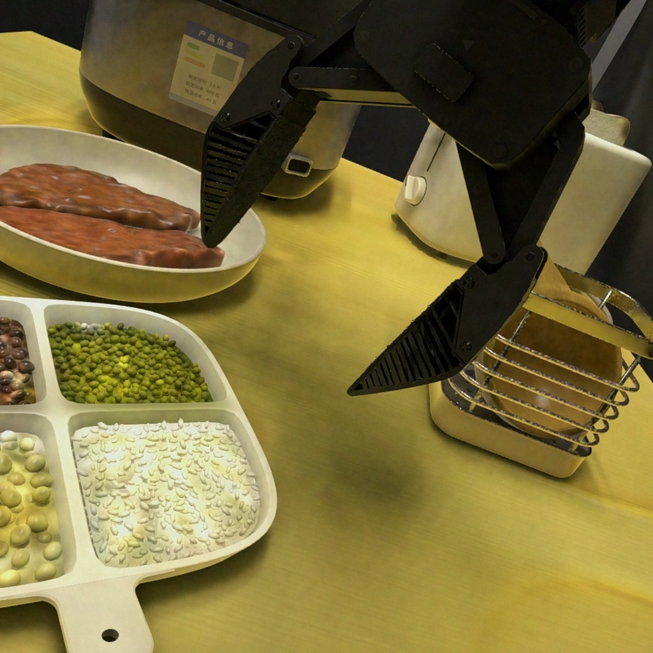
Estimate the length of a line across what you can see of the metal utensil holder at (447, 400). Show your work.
Physical size: about 13.3 cm
Edge pixels: (486, 450), (609, 285)
Apparent size = sqrt((609 - 486)^2 + (450 - 285)^2) = 206 px
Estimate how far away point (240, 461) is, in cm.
27.1
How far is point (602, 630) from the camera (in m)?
0.286
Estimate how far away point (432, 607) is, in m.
0.261
